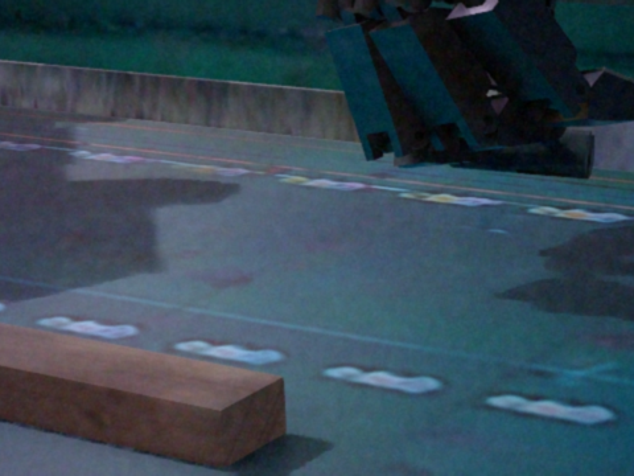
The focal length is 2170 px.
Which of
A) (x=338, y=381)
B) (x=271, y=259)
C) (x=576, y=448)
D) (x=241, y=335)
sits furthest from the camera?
(x=271, y=259)

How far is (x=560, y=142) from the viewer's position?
99.9cm

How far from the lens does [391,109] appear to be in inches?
37.78

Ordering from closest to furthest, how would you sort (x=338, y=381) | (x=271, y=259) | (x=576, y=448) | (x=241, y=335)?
(x=576, y=448), (x=338, y=381), (x=241, y=335), (x=271, y=259)

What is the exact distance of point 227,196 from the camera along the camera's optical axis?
3.843 ft

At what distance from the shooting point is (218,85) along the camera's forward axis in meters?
1.41

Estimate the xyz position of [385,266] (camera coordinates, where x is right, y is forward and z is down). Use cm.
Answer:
(3.2, 103.5, 1.4)

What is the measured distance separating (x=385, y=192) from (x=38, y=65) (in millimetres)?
403

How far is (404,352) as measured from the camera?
915mm

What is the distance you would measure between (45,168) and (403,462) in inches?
19.81

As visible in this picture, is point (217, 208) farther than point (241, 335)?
Yes

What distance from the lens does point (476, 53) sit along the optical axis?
0.93 metres

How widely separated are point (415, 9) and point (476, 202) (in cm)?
23.0

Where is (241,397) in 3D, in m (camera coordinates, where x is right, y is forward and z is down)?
(-0.028, 0.803, 0.059)

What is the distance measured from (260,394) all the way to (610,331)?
0.19 metres

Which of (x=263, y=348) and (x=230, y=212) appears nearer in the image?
(x=263, y=348)

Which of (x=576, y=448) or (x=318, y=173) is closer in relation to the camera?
(x=576, y=448)

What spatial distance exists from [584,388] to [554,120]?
0.449 ft

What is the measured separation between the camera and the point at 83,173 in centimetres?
123.3

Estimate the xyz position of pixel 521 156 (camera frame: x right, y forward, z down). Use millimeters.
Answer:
(94, 1005, -38)

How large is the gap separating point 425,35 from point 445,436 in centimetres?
19.3

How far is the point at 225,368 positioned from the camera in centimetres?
83.3

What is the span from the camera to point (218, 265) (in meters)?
1.05
